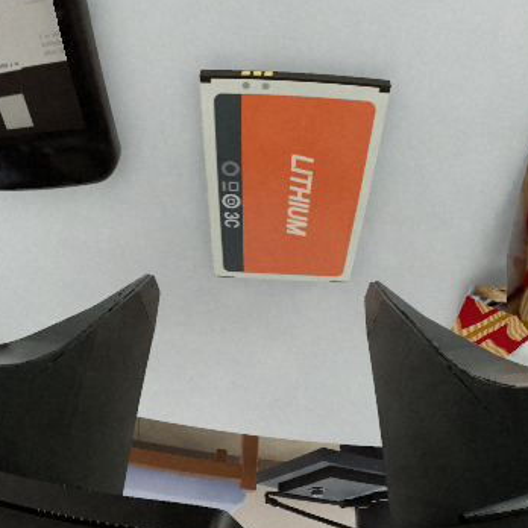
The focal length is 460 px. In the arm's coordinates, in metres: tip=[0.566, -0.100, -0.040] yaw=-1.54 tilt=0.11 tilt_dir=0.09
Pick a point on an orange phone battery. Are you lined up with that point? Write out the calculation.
Orange phone battery: pixel (307, 223)
Where the gripper would land: (264, 221)
Offset right in the image ≈ 0.015 m
Offset up in the image ≈ 0.000 m
Image right, in the arm's axes = (cos(yaw), sin(yaw)) = (cos(-1.54), sin(-1.54)) = (0.031, -1.000)
Image up, in the arm's axes = (-sin(yaw), cos(yaw)) = (1.000, 0.031)
Move = offset right × image right + offset up × image up = 0.015 × (0.031, -1.000) + 0.000 × (1.000, 0.031) = (0.000, -0.015) m
Goal = tip + move = (0.566, -0.100) + (0.000, -0.015) = (0.566, -0.115) m
Length of the move = √(0.000² + (-0.015)²) = 0.015 m
Lined up (within 0.02 m)? 0.015 < 0.02, so yes
